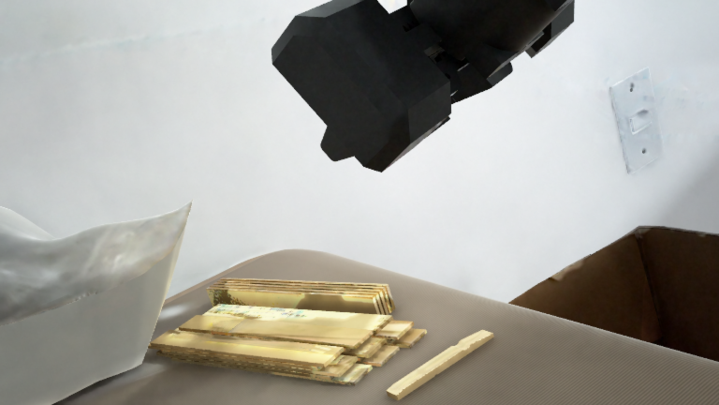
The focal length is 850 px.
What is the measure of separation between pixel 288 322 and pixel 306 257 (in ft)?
0.50

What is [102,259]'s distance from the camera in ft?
1.72

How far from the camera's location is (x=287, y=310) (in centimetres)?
59.8

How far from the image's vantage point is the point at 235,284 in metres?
0.66

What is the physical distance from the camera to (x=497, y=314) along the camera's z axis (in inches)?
20.65

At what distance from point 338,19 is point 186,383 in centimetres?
33.6

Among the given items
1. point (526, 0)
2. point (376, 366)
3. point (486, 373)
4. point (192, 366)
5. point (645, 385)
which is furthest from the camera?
point (192, 366)

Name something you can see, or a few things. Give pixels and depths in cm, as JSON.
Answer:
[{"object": "pale peg", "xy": [462, 350], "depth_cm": 48.5}, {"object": "slat", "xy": [308, 291], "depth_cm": 59.9}]

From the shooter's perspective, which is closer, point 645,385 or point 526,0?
point 526,0

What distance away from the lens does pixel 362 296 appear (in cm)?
56.1

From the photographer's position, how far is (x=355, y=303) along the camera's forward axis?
22.36 inches

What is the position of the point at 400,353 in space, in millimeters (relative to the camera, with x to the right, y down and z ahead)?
(25, 91, 513)

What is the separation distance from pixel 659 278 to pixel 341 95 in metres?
0.68

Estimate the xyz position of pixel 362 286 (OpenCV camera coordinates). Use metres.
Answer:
(0.002, 0.057, 0.577)

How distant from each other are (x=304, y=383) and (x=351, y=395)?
0.134 ft

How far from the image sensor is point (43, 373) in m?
0.55

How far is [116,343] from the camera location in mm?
569

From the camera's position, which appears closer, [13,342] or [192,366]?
[13,342]
